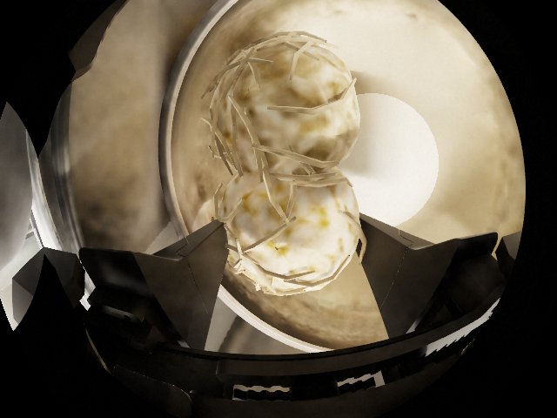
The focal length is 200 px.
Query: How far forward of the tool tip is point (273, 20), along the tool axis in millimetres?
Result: 21 millimeters ahead.
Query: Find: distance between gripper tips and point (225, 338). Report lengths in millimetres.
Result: Distance is 274 millimeters.
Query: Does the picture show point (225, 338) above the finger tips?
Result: No.
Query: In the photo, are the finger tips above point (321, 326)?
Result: Yes.
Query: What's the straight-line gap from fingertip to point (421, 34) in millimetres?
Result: Point (421, 34) is 150 millimeters away.
